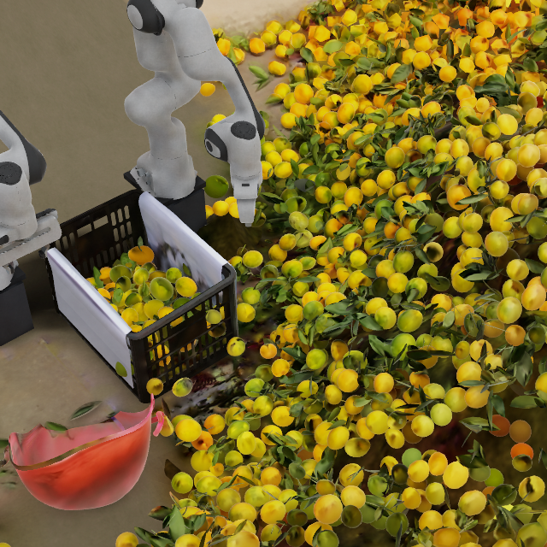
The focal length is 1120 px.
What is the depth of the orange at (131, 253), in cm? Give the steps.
Real size ≈ 9.0 cm
Opposite edges: (120, 259), (147, 246)
Size in the image = √((147 - 120)² + (259 - 246)²) = 30 px
Distance from the camera = focal length · real size / size in the image = 1120 · 9.0 / 30 = 336.0 cm
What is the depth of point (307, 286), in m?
3.225
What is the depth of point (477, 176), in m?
2.974
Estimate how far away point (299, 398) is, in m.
2.948
